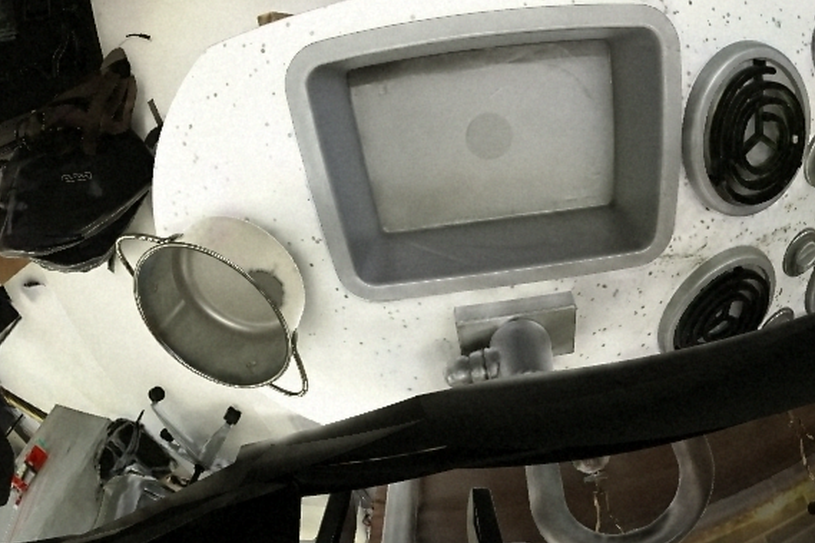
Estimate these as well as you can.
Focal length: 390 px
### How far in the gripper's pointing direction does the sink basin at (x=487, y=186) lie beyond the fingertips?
8.4in

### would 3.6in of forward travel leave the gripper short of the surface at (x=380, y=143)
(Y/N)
Y

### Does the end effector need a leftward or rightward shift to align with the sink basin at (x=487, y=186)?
right

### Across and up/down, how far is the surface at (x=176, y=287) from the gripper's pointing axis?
8.0in left, 1.3in up

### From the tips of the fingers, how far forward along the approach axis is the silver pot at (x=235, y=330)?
7.7in

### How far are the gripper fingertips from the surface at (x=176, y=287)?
10.5in

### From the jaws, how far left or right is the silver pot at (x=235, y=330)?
6.3in left

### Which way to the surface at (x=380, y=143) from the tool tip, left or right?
left

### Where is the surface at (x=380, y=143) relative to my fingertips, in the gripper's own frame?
1.2in left, 5.8in up, 8.0in forward

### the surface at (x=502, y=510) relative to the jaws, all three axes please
2.8in right, 6.2in down, 5.6in forward

